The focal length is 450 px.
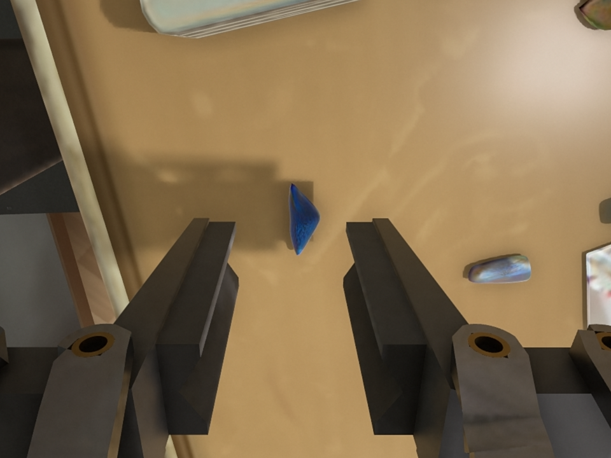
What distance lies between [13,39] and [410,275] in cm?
52.5

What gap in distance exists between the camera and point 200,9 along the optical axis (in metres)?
0.102

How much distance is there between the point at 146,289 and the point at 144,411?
0.027 m

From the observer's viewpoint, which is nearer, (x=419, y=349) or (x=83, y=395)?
(x=83, y=395)

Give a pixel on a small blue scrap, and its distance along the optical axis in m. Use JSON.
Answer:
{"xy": [304, 228], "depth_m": 0.156}

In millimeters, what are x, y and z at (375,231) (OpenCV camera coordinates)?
(19, 1, 122)

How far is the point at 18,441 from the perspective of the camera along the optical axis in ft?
0.218

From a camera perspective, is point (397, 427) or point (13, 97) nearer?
point (397, 427)

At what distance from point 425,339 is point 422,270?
24mm

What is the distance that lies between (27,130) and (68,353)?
48.5cm

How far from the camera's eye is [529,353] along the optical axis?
0.074m

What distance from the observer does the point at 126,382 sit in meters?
0.062

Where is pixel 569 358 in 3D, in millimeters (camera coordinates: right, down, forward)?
(42, 21, 73)

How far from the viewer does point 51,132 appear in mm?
505

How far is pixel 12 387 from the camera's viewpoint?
6.4 centimetres

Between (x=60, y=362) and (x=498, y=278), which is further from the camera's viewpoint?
(x=498, y=278)

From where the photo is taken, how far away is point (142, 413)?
0.227 ft

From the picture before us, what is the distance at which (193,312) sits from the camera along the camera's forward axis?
8.5 cm
